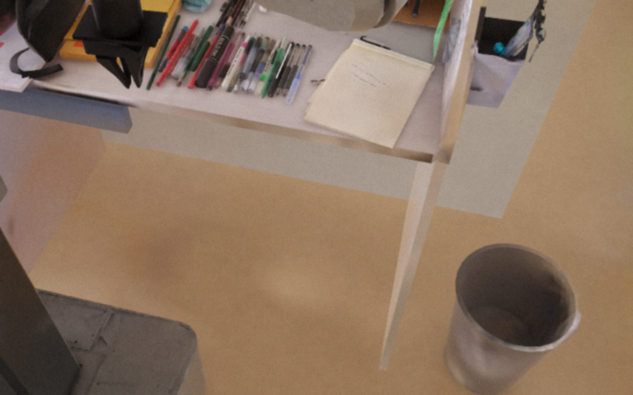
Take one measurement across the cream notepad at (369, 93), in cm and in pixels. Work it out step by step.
True span ≈ 13.8 cm
Edge pixels: (324, 78), (412, 108)
Apparent span = √((412 - 324)² + (108 - 78)²) = 93 px
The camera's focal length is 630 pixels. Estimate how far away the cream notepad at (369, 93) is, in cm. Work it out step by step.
Depth = focal length × true span / apparent span = 630 × 13.8 / 93 = 93.5 cm
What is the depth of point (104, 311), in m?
1.244
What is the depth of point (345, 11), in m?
0.360
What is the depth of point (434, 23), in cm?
103.0
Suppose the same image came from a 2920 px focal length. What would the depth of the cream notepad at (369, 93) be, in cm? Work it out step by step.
Depth = focal length × true span / apparent span = 2920 × 13.8 / 93 = 433.3 cm
